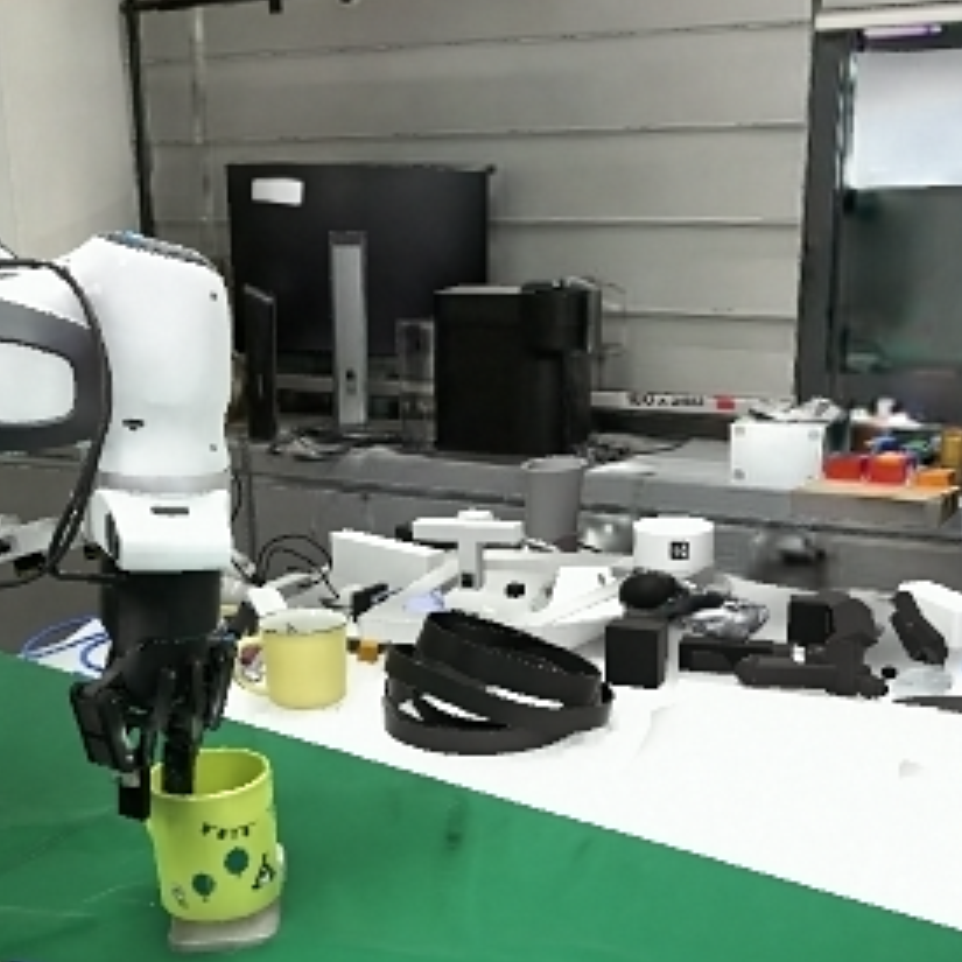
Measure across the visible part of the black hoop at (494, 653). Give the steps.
True size ~ 18.2 cm
Edges: (421, 629), (597, 688)
Size in the image = sqrt((597 - 421)**2 + (688 - 629)**2) = 186 px
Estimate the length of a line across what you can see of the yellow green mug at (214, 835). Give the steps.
True size ~ 8.2 cm
Edges: (154, 841), (275, 829)
Size in the image = sqrt((275 - 154)**2 + (841 - 829)**2) = 122 px
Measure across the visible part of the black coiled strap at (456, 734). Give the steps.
True size ~ 15.4 cm
Edges: (382, 719), (531, 750)
Size in the image = sqrt((531 - 382)**2 + (750 - 719)**2) = 152 px
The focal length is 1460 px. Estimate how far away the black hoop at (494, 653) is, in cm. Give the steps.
Depth = focal length * true size / size in the image = 1460 * 18.2 / 186 = 142.9 cm
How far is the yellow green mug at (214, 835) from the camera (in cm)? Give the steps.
Depth = focal length * true size / size in the image = 1460 * 8.2 / 122 = 98.1 cm
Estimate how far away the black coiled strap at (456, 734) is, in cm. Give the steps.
Depth = focal length * true size / size in the image = 1460 * 15.4 / 152 = 147.9 cm
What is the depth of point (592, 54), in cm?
252.7
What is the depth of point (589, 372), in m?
2.596
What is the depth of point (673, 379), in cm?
263.4
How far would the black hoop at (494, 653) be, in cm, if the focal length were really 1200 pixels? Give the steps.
Depth = focal length * true size / size in the image = 1200 * 18.2 / 186 = 117.4 cm
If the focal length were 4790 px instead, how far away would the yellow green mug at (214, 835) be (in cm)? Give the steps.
Depth = focal length * true size / size in the image = 4790 * 8.2 / 122 = 322.0 cm
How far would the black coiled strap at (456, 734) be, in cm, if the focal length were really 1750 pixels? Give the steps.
Depth = focal length * true size / size in the image = 1750 * 15.4 / 152 = 177.3 cm
